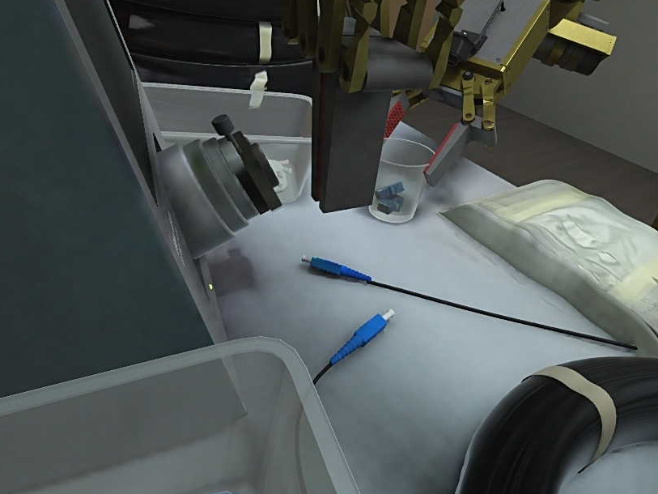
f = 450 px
- Quick one: depth of the black cable coil near (621,401)? I need it in meters. Format: JSON
- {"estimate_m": 0.220}
- So how far away from us is point (591,353) in this picture? I need it in meters. Format: JSON
- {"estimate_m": 0.302}
- Which would the camera see as farther away: the blue fiber connector near (376,327) or point (401,58)? Format: JSON
- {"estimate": "blue fiber connector near (376,327)"}
